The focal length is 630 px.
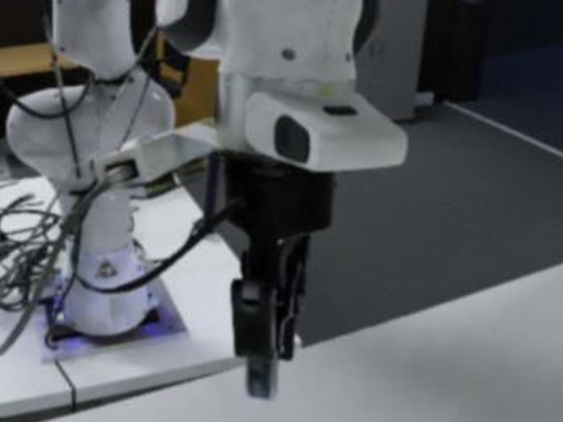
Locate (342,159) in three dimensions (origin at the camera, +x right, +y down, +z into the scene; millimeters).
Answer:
(32, -27, 333)

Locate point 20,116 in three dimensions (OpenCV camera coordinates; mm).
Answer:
(-367, -133, 830)

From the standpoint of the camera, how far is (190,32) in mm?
407

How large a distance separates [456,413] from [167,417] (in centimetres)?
32.4

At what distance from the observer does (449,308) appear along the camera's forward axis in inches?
34.44

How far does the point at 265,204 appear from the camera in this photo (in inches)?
15.29

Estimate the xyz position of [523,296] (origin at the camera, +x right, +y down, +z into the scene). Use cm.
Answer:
(36.9, 12.9, 91.1)

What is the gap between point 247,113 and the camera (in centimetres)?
36.8

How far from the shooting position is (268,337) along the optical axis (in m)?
0.386

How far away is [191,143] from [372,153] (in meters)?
0.125

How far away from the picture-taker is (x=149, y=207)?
1508mm

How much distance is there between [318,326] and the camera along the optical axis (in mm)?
2377

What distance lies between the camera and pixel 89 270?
95.8cm

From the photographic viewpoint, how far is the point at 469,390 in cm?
70.9
